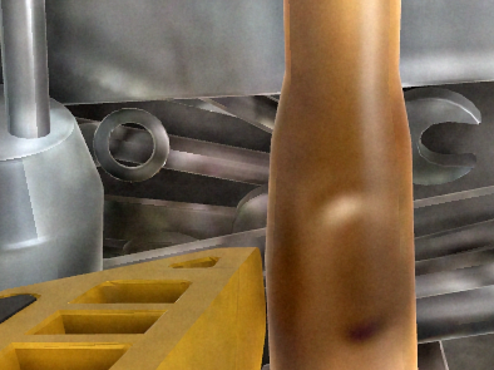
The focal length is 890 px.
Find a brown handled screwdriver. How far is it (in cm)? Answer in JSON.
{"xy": [314, 340], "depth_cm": 12.7}
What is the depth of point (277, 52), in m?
0.138
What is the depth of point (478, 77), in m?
0.141
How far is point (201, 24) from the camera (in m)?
0.136
